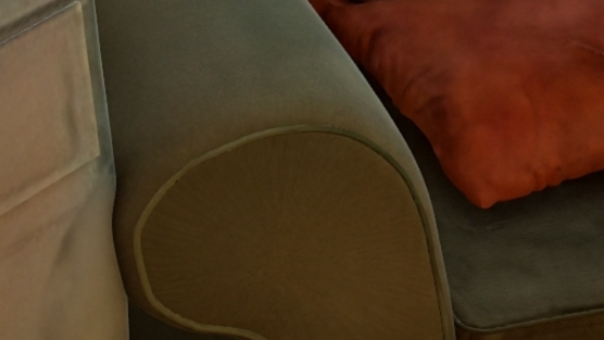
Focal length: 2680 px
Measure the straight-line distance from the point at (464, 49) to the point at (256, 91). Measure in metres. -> 0.42
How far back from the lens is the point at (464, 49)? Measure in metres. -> 2.60
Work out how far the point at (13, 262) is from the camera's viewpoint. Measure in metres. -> 2.11
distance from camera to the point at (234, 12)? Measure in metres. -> 2.34
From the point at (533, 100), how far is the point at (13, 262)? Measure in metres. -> 0.64
